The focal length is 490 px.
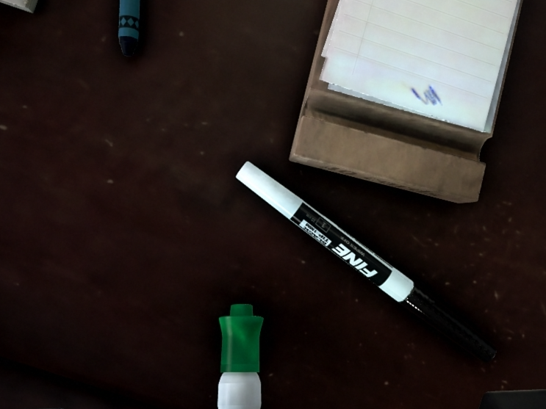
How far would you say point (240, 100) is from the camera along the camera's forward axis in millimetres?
215

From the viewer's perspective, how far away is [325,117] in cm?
20.6

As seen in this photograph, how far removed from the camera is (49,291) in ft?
0.680

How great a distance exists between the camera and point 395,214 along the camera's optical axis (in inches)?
8.60

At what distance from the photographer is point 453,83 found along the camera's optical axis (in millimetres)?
198

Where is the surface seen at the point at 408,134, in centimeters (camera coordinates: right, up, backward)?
(5.8, 3.0, -20.9)

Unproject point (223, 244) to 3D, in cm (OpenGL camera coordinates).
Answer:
(-2.1, -1.7, -21.3)

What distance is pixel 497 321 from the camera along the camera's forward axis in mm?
220

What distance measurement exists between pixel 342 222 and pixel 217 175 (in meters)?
0.058

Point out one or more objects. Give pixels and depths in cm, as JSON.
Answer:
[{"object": "marker", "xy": [364, 266], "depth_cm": 20.6}, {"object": "notepad", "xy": [379, 120], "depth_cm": 20.8}]

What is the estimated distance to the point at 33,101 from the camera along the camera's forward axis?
0.687 ft

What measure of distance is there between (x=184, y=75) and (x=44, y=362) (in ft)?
0.441

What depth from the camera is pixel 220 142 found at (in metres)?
0.214

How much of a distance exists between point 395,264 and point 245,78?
4.19 inches

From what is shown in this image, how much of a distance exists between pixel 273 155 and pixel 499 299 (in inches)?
4.82

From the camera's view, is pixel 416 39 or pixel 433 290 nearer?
pixel 416 39
